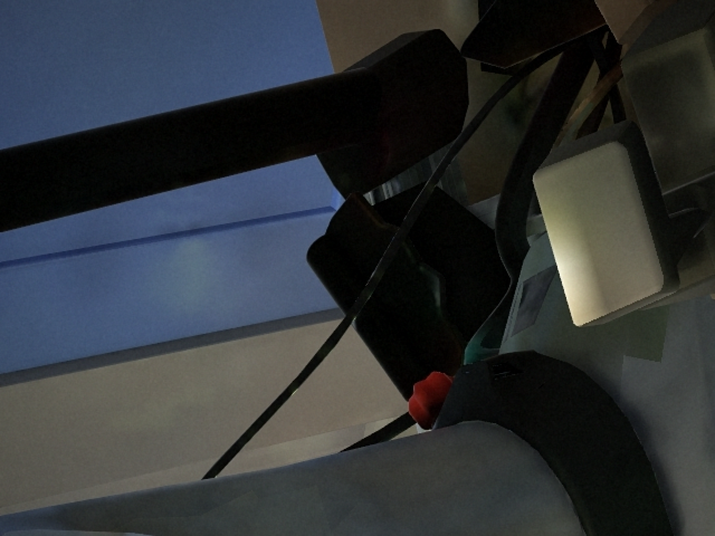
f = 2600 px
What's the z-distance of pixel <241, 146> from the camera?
1.17 m
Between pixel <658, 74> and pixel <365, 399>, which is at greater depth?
pixel <365, 399>
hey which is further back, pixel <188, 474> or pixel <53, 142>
pixel <188, 474>
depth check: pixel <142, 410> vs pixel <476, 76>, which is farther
pixel <142, 410>
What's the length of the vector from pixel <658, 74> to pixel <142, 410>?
1.79 m
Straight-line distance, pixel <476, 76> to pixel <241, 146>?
0.13 m
